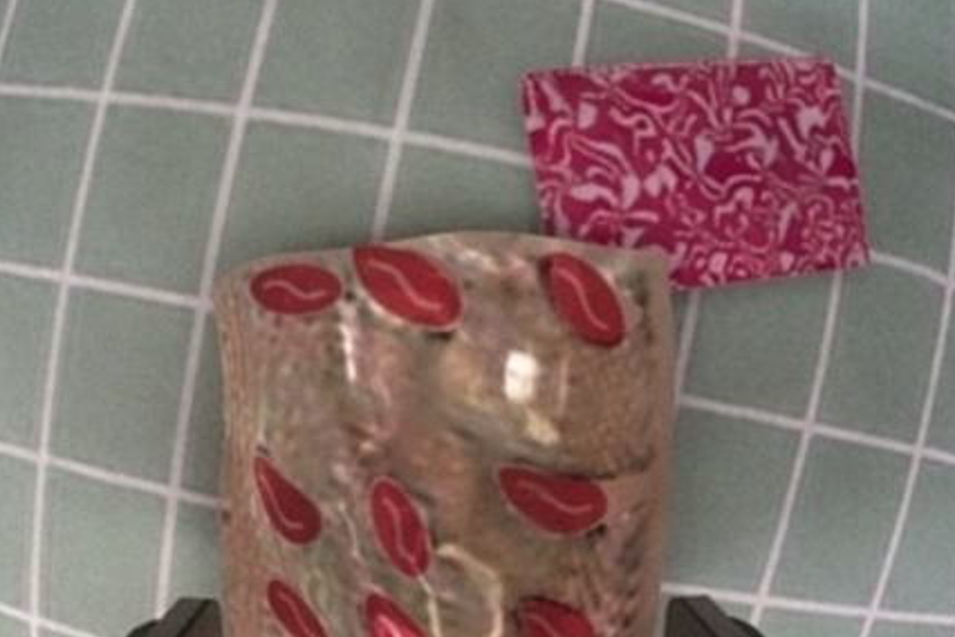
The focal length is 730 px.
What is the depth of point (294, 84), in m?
0.17
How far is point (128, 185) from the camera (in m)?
0.17
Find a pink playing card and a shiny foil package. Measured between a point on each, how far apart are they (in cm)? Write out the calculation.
Pink playing card: pixel (722, 207), depth ≈ 16.4 cm
Shiny foil package: pixel (388, 469), depth ≈ 13.4 cm
Offset across the image ≈ 9.8 cm
Depth offset = 16.4 − 13.4 = 3.0 cm
Straight-line distance = √(offset across the image² + depth offset²) = √(9.8² + 3.0²) = 10.2 cm
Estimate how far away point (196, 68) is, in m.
0.16
